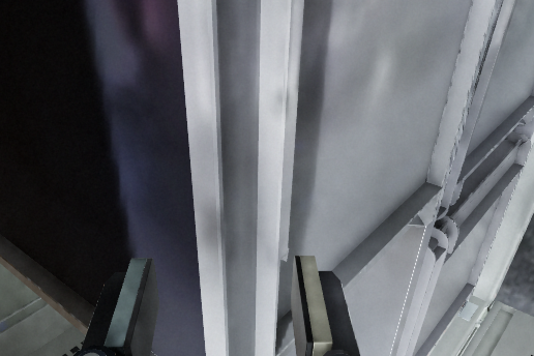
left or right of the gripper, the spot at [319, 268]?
To bring the tool in line with the spot at [319, 268], nudge it right.

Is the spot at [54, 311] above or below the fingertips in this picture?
In the picture, the spot at [54, 311] is below the fingertips.

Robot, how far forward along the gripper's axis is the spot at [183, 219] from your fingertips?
Along where the gripper points, the separation between its tips and the spot at [183, 219] is 7.5 centimetres.

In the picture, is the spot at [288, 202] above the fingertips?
Yes.

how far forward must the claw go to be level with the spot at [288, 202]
For the fingertips to be even with the spot at [288, 202], the arm must advance 7.7 centimetres.

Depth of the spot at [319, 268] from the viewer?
The camera depth at the spot at [319, 268] is 34.1 centimetres.

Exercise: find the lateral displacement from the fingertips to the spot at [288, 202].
The left/right displacement of the spot at [288, 202] relative to the tool tip is 2.7 centimetres right.

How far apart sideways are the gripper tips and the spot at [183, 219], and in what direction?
The arm's lateral step to align the jaws with the spot at [183, 219] is 2.3 centimetres left.

